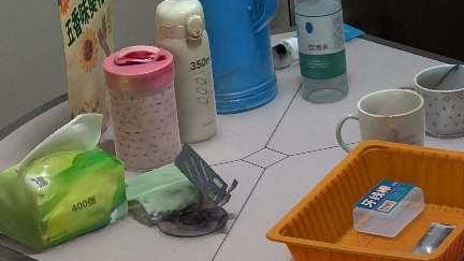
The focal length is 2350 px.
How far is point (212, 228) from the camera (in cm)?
269.7
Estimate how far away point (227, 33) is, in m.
2.96
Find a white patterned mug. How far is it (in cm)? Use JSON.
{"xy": [444, 93], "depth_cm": 285.2}
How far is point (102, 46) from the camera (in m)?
2.95
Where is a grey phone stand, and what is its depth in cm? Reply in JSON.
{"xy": [205, 218], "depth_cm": 271.6}
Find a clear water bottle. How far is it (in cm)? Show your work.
Location: (322, 69)
Edges: (296, 30), (343, 25)
Size in pixels = sqrt((343 - 296)^2 + (30 - 25)^2) = 47 px
Real size ≈ 6.0 cm
Distance from the camera = focal length * real size / size in pixels = 2350 * 6.0 / 47 = 300.0 cm
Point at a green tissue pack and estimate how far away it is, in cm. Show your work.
Location: (87, 176)
Edges: (39, 145), (79, 237)
Size in pixels = sqrt((79 - 39)^2 + (237 - 145)^2) = 100 px
Real size ≈ 11.6 cm
Distance from the camera = focal length * real size / size in pixels = 2350 * 11.6 / 100 = 272.6 cm
